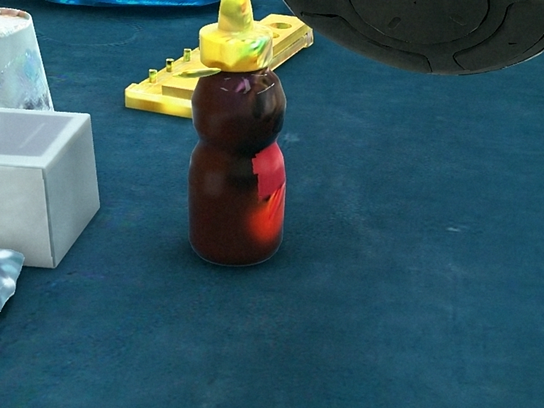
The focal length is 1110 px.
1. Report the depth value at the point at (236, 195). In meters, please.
Approx. 0.593 m
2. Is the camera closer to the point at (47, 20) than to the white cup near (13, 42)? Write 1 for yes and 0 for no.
0
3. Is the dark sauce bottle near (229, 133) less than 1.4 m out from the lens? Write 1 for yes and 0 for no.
1
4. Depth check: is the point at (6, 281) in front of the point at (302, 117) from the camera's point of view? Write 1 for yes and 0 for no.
1
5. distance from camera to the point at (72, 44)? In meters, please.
Approx. 1.000 m
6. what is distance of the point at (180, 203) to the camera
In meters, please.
Approx. 0.693 m
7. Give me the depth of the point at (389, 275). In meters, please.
Approx. 0.613 m
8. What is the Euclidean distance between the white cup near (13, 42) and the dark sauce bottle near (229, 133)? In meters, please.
Approx. 0.224 m
